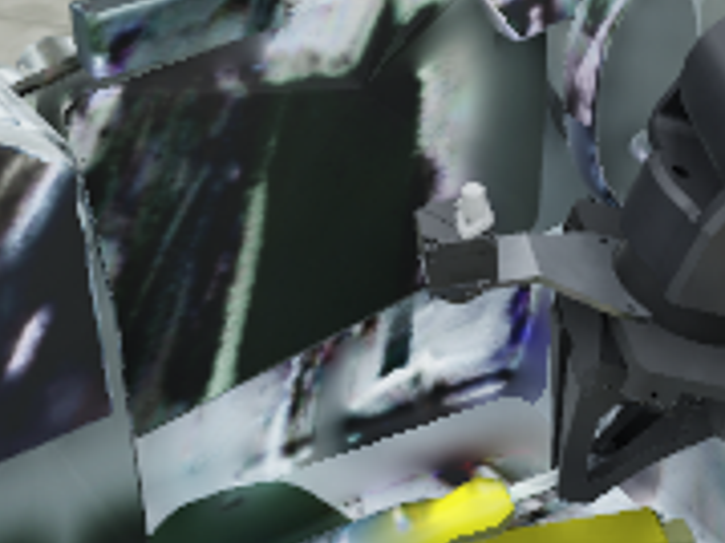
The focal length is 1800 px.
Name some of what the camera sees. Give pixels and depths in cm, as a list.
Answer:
- grey metal gearbox housing (155, 224): 66.8 cm

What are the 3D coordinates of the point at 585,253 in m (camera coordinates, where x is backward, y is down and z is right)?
(-0.647, -0.007, 0.081)

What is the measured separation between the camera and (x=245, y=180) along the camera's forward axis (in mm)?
679

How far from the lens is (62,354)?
605 mm

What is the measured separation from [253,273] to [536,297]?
20.3 cm

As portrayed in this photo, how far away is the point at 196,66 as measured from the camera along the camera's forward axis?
648 millimetres

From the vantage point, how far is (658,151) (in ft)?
2.055

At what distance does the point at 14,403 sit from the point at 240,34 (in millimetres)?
153

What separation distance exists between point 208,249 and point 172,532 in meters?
0.176

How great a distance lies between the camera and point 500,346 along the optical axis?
2.857 ft

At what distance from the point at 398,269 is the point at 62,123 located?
17.2cm

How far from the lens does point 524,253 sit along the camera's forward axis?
0.634 m

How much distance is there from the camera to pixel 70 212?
0.579m

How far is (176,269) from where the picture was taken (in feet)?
2.241

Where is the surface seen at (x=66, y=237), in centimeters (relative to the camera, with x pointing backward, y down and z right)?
(-58.3, -1.1, -9.5)
